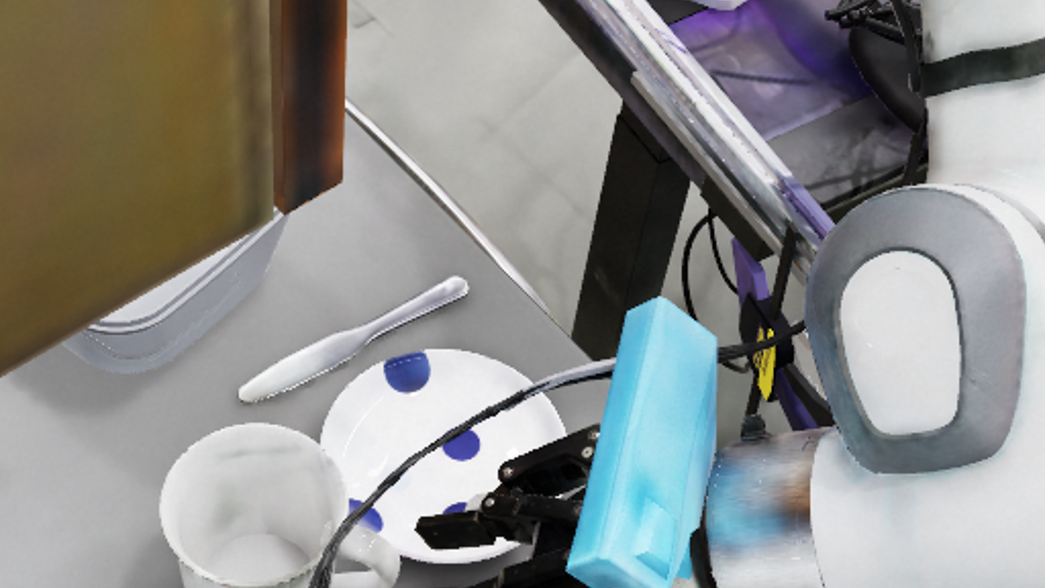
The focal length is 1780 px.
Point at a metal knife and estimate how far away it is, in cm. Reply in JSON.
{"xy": [268, 380], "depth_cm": 103.2}
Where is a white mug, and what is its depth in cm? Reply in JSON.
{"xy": [217, 501], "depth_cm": 94.0}
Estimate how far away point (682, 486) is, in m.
0.730
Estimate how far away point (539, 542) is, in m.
0.841
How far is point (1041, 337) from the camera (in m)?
0.677
